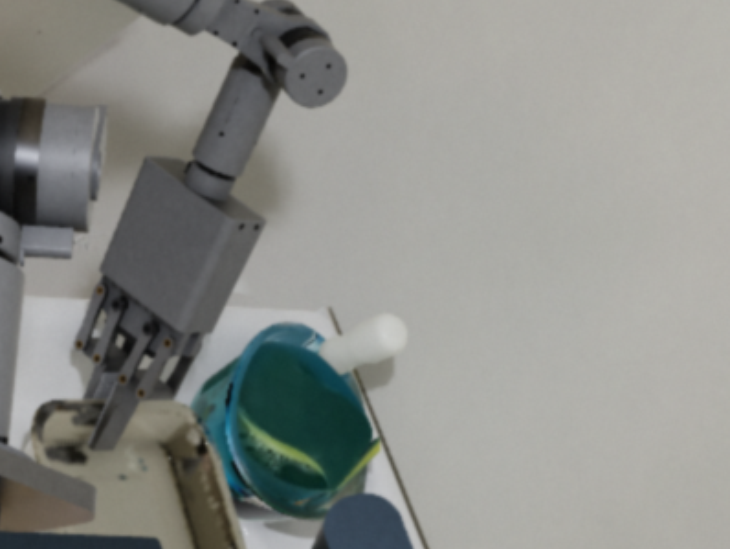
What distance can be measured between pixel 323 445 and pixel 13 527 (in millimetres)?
745

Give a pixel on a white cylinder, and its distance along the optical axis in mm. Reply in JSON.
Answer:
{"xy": [340, 349], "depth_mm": 2842}

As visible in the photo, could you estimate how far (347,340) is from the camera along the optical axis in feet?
9.30

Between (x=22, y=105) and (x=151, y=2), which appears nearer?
(x=22, y=105)

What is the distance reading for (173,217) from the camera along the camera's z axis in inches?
103.57

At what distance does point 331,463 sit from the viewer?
281.0 centimetres

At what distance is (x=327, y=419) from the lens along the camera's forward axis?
9.247ft

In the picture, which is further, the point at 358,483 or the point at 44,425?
the point at 358,483

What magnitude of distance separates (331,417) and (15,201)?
0.77 m

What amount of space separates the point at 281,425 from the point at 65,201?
2.411 feet

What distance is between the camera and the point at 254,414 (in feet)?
9.15

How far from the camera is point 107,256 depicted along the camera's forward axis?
2.67 metres

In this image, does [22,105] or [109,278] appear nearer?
[22,105]

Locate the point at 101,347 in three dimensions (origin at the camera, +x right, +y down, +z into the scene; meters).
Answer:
(-0.191, 0.053, 2.676)

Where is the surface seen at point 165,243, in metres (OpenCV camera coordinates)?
(-0.142, -0.022, 2.635)

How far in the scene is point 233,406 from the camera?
277.5cm

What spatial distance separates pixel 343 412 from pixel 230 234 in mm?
273

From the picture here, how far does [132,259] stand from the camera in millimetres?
2654
